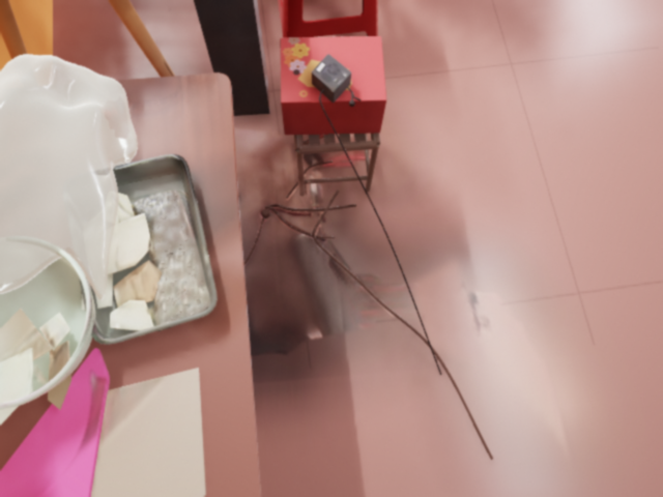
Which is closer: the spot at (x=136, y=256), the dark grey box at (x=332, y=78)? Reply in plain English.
The spot at (x=136, y=256) is in front.
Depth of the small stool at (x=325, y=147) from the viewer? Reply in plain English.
149 centimetres or so.
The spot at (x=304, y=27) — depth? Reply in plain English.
181 centimetres.
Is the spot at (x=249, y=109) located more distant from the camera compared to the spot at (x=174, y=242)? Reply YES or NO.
YES.
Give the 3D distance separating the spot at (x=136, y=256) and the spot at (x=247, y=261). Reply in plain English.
57 centimetres or so.
